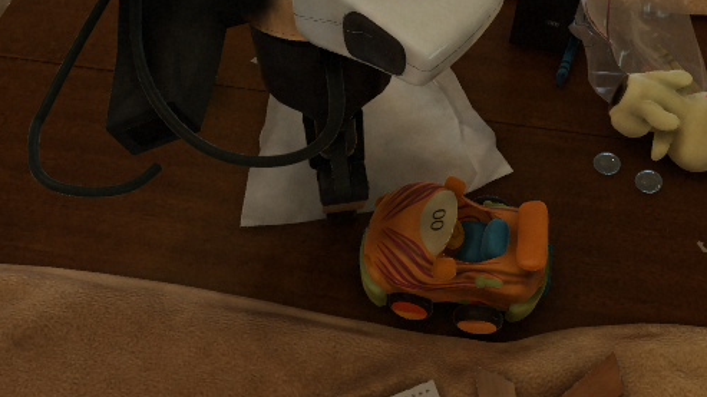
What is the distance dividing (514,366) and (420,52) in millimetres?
205

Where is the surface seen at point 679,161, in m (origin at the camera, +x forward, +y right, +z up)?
(0.499, 0.239, 0.026)

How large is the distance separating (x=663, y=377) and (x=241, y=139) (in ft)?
1.13

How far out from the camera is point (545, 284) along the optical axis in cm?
42.3

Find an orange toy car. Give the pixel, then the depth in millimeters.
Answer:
(449, 231), 402 millimeters

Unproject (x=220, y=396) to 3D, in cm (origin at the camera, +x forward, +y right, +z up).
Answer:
(40.9, -8.1, -12.2)

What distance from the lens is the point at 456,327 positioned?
439mm

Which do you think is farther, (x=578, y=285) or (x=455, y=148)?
(x=455, y=148)

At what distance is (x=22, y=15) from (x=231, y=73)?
0.687 feet

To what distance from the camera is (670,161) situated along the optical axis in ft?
1.69

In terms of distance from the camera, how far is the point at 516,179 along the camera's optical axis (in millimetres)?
508

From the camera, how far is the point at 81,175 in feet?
1.71

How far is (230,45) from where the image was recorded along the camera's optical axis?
0.60 metres

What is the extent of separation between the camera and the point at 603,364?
401mm

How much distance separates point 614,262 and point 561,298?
0.161 ft

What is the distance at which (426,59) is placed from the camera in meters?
0.28
